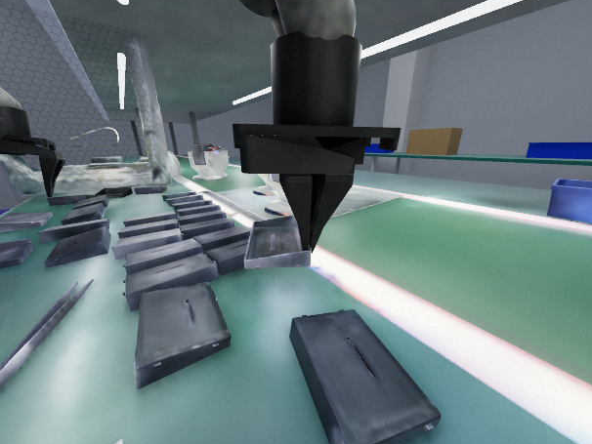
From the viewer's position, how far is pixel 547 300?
19.6cm

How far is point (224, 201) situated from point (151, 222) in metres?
0.186

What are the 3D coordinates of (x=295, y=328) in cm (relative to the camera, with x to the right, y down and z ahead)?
(0.0, 7.4, 14.8)

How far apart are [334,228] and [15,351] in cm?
34.7

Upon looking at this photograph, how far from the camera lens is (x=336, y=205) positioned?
0.482ft

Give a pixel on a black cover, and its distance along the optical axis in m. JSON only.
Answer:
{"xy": [177, 321], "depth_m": 0.159}

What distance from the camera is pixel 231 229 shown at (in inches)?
13.17

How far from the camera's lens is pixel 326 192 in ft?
0.455

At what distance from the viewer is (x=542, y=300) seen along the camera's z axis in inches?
7.74

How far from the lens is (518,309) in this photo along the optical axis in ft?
0.609

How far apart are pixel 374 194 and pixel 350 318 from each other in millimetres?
478

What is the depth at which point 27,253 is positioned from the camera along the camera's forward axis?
0.930 feet

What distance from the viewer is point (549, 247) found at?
29.4cm

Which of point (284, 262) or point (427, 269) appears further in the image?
point (427, 269)

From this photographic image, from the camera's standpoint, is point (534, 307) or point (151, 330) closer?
point (151, 330)

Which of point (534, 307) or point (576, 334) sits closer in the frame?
point (576, 334)

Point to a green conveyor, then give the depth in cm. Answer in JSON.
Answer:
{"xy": [528, 286], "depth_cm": 21.5}

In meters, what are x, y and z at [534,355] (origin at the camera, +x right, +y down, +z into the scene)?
(0.165, 0.092, 0.146)

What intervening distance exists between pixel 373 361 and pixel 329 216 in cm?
9.6

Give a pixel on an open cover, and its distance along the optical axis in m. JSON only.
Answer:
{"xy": [263, 242], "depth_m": 0.214}
